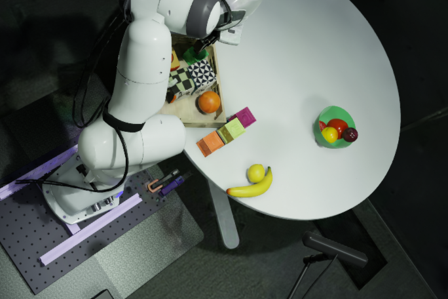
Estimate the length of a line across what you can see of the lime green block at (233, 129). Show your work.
Real size ~ 7.4 cm
Edge pixels: (222, 137), (241, 124)
Size in pixels = sqrt((241 - 222)**2 + (137 - 124)**2) = 23 px
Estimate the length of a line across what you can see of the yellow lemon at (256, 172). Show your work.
Real size ~ 6.0 cm
Edge pixels: (256, 163), (256, 182)
Size in pixels = 182 - 163 = 19 px
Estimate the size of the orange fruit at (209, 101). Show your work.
Real size ~ 6.9 cm
Edge pixels: (209, 91), (209, 113)
Size in pixels = 113 - 91 = 22 px
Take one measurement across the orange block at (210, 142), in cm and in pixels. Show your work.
Real size ~ 7.3 cm
Edge pixels: (200, 150), (219, 137)
Size in pixels = sqrt((219 - 200)**2 + (150 - 137)**2) = 23 px
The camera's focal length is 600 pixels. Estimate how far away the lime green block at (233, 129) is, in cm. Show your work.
Depth = focal length * real size / size in pixels = 600 * 7.4 / 23 = 193.0 cm
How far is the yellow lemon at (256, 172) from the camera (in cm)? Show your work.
Depth = focal length * real size / size in pixels = 600 * 6.0 / 19 = 189.5 cm
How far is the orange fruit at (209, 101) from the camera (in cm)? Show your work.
Depth = focal length * real size / size in pixels = 600 * 6.9 / 22 = 188.2 cm
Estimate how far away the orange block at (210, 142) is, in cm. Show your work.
Depth = focal length * real size / size in pixels = 600 * 7.3 / 23 = 190.4 cm
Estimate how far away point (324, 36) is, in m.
2.258
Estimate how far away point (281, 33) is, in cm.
217.8
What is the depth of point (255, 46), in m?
2.114
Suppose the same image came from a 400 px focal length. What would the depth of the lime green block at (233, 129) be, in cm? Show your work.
Depth = focal length * real size / size in pixels = 400 * 7.4 / 23 = 128.7 cm
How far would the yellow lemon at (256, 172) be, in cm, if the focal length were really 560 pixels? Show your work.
Depth = focal length * real size / size in pixels = 560 * 6.0 / 19 = 176.8 cm
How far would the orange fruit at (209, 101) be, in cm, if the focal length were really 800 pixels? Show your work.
Depth = focal length * real size / size in pixels = 800 * 6.9 / 22 = 250.9 cm
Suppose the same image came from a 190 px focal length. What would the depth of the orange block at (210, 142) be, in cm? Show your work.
Depth = focal length * real size / size in pixels = 190 * 7.3 / 23 = 60.3 cm
